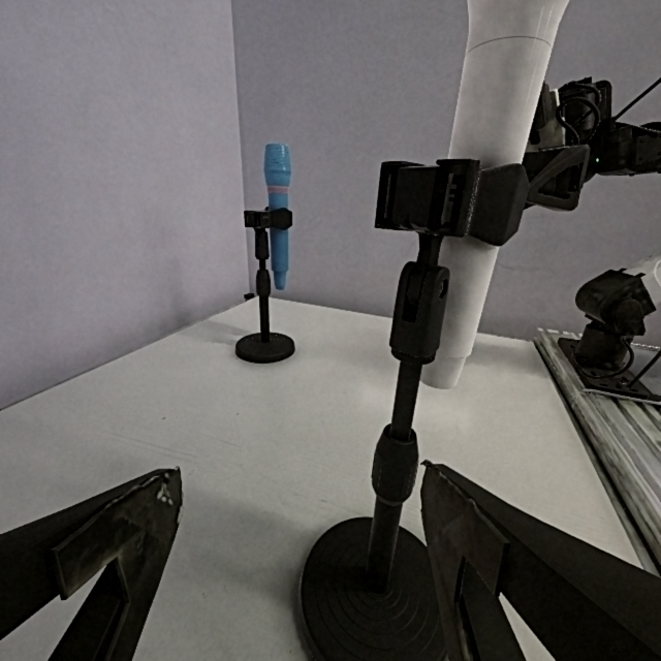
Query: is the camera less than 10in away from the blue microphone located at (x=278, y=164)
Result: No.
Query: What's the camera depth reading for point (x=297, y=420)? [inches]
Result: 16.5in.
Query: What's the camera-distance offset of point (x=357, y=448) beyond point (x=213, y=656)? [inches]
Result: 6.9in.
Query: Can you estimate how far point (x=43, y=488) is from the blue microphone located at (x=278, y=164)? [inches]
Result: 19.5in.
